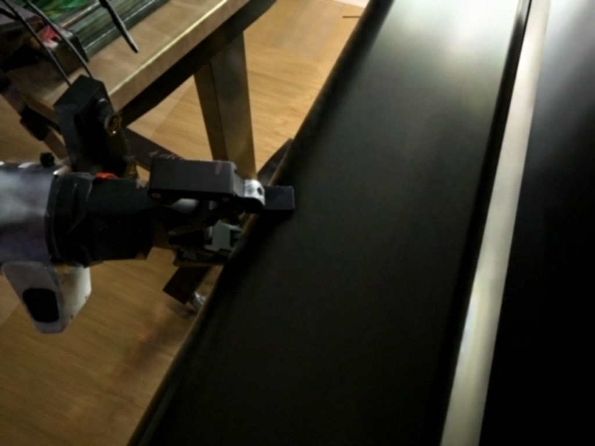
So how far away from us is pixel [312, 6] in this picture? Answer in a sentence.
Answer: It's 1859 mm away.
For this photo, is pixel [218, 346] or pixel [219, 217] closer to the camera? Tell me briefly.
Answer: pixel [218, 346]
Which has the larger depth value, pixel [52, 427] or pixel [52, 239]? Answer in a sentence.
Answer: That would be pixel [52, 427].
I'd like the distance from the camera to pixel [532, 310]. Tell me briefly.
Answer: 301 mm, roughly.
